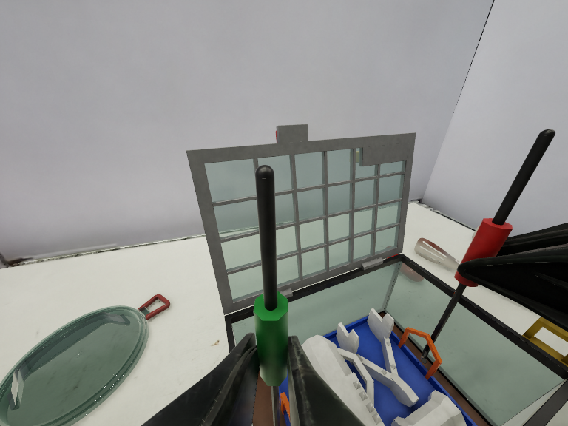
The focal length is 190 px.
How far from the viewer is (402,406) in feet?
0.624

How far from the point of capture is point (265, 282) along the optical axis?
0.252 ft

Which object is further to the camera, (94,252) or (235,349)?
(94,252)

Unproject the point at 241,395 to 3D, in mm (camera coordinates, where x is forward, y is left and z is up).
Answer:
(64, 14, -60)

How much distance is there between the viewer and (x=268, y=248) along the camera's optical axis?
6.9 cm

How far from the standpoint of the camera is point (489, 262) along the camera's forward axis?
0.449ft

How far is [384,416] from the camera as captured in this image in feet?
0.605

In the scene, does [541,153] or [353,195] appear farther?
[353,195]

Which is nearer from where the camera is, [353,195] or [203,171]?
[203,171]

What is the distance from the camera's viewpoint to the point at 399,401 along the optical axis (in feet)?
0.633

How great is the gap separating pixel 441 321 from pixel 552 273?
0.099 meters

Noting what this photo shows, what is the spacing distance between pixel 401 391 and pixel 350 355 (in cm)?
5.3

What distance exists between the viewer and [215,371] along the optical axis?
0.220 ft

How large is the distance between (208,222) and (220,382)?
10.8cm

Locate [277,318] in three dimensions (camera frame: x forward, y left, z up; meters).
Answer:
(0.080, 0.003, -0.044)

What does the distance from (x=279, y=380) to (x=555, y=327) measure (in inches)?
8.22

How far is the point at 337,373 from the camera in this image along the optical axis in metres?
0.180
